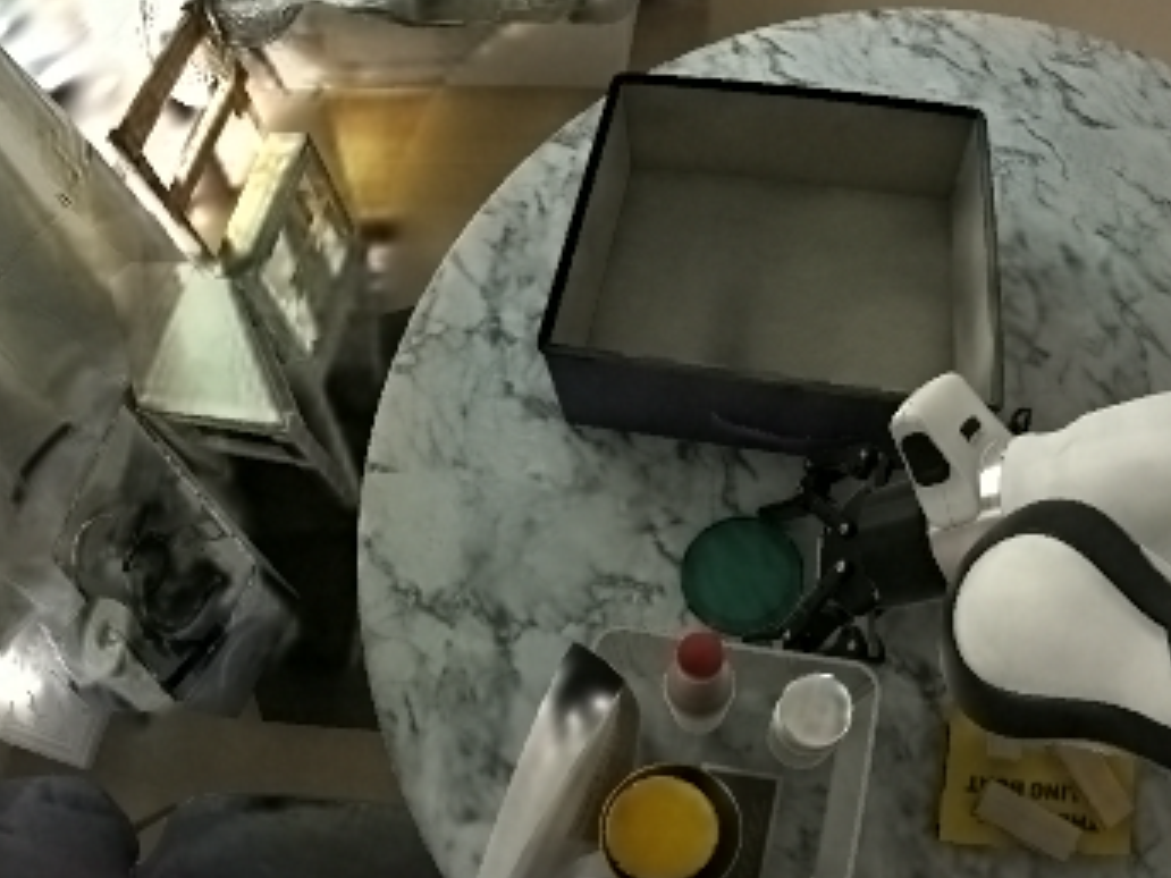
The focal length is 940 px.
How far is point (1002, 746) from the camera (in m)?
0.54
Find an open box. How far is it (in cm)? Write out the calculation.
Pixel: (808, 321)
Edge pixels: (565, 241), (1000, 295)
Size in the image = sqrt((1000 - 565)^2 + (295 - 241)^2) = 438 px
Real size: about 31.1 cm
Distance from the camera = focal length * real size / size in the image = 940 * 31.1 / 438 = 66.7 cm
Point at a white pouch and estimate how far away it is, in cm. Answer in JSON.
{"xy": [553, 818], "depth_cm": 38.2}
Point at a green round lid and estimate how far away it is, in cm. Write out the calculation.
Pixel: (767, 563)
Edge pixels: (681, 586), (802, 562)
Size in the image = sqrt((802 - 681)^2 + (586 - 562)^2) = 123 px
Real size: about 8.7 cm
Distance from the camera = focal length * real size / size in the image = 940 * 8.7 / 123 = 66.5 cm
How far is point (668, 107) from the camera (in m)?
0.75
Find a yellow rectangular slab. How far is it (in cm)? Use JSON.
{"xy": [965, 784], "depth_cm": 54.8}
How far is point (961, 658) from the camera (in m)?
0.34
